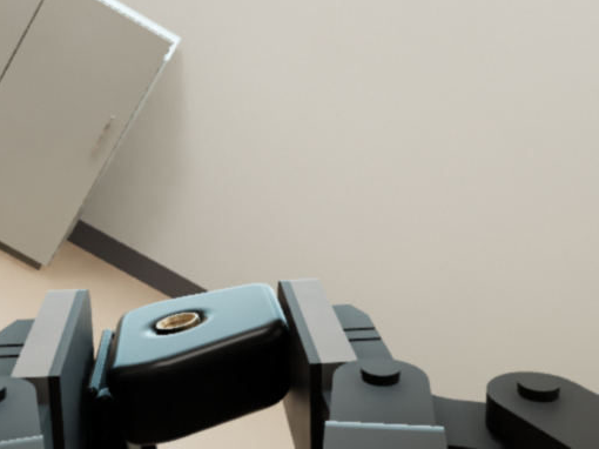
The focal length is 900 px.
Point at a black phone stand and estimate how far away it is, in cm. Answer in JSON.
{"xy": [135, 393], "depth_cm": 13.5}
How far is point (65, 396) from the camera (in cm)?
12.4
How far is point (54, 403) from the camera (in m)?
0.120
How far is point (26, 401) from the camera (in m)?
0.111
